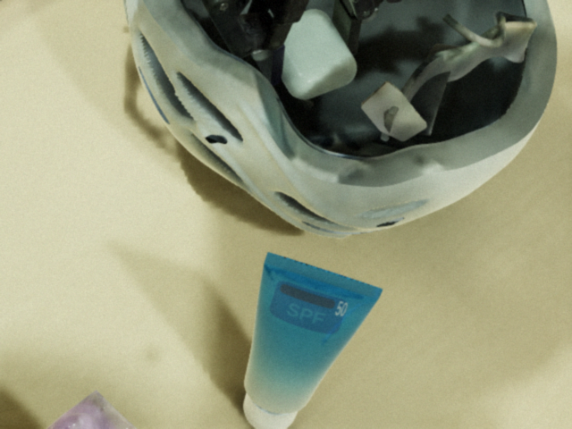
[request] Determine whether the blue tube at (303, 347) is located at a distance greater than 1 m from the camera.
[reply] No
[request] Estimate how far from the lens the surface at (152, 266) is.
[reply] 0.802 m
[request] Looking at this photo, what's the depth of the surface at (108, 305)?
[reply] 0.784 m
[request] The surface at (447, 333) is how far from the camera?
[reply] 0.811 m
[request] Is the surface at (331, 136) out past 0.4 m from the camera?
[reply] Yes
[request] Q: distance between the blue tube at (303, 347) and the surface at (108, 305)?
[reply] 0.147 m
